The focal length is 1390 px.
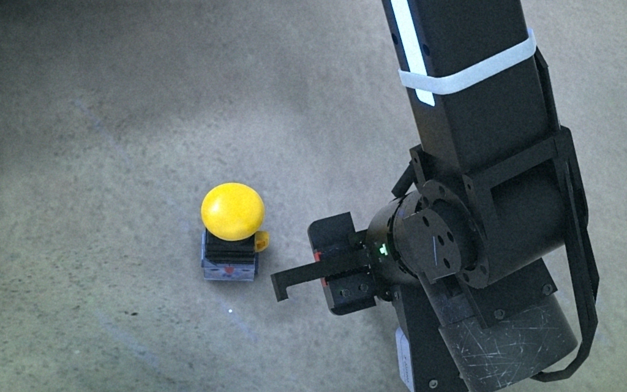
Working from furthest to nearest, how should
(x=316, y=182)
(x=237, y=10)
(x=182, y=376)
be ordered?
(x=237, y=10) > (x=316, y=182) > (x=182, y=376)

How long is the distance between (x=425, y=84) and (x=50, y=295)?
1.232 ft

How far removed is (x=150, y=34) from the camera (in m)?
1.03

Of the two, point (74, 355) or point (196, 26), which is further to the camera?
point (196, 26)

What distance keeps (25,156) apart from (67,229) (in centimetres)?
6.6

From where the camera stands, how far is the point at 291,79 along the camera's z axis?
1.02 metres

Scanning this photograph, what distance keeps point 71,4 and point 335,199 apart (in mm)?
255

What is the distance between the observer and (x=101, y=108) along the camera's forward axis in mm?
1001

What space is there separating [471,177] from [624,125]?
0.41 meters

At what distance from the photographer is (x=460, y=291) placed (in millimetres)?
738

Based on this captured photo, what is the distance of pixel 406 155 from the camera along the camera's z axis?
1.00 metres

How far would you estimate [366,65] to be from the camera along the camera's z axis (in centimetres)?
103.6

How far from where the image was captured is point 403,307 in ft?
2.70

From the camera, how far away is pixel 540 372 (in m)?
0.76

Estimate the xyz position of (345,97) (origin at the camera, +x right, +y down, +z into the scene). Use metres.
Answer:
(0.023, -0.072, 1.020)

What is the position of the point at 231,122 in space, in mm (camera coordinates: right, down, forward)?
(-59, -53, 1003)

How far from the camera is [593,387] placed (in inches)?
36.31

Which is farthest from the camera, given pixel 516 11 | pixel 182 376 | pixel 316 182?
pixel 316 182

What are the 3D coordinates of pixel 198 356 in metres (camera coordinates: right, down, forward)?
(-0.075, 0.105, 0.913)

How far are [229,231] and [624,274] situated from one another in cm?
28.3

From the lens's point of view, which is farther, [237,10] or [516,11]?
[237,10]

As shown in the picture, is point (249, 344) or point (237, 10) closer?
point (249, 344)

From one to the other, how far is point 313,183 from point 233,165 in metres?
0.06
